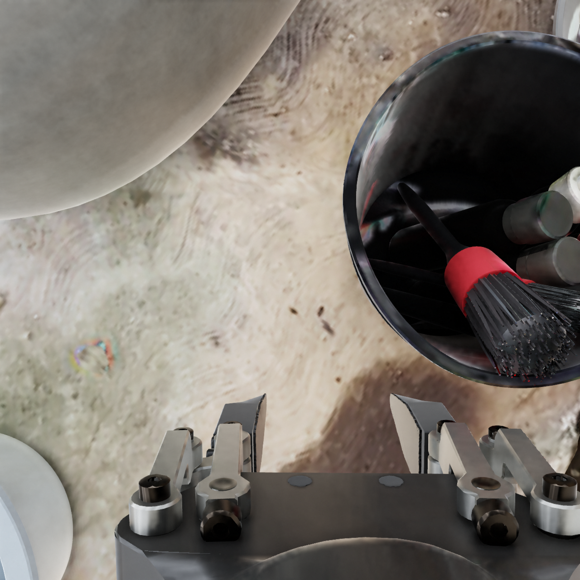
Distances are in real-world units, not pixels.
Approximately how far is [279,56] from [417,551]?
44.7cm

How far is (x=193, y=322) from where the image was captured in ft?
1.557

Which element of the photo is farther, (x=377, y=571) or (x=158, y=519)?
(x=158, y=519)

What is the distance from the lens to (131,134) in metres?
0.333

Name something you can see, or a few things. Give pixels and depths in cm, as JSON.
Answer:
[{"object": "brush", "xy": [516, 328], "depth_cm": 26.6}]

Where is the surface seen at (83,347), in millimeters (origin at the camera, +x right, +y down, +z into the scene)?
(-160, 44, 479)

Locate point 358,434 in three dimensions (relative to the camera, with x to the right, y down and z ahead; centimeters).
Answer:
(5.1, 10.8, 46.4)

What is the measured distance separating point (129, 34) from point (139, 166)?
4.68 inches

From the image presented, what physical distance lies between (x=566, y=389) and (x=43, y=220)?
0.418 m

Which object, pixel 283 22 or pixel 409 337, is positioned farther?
pixel 283 22

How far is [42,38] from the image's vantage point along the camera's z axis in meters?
0.249

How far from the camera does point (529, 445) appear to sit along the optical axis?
0.464ft

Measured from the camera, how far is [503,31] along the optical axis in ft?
0.948

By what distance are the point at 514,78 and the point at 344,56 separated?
0.605 ft

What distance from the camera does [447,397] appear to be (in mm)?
462

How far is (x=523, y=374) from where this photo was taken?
0.884 feet

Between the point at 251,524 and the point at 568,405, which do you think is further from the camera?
the point at 568,405

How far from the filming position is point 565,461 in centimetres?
45.5
